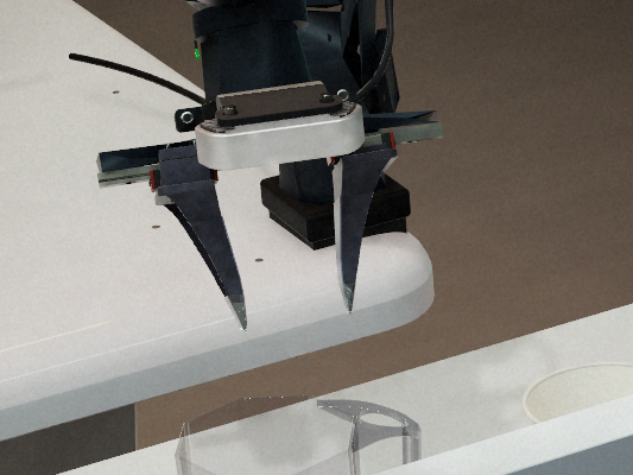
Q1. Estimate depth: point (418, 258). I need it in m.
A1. Roughly 1.66 m from the viewpoint.

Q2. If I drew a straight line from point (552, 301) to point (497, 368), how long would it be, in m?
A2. Somewhere around 1.86 m.

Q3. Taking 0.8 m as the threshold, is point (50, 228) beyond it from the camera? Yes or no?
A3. yes

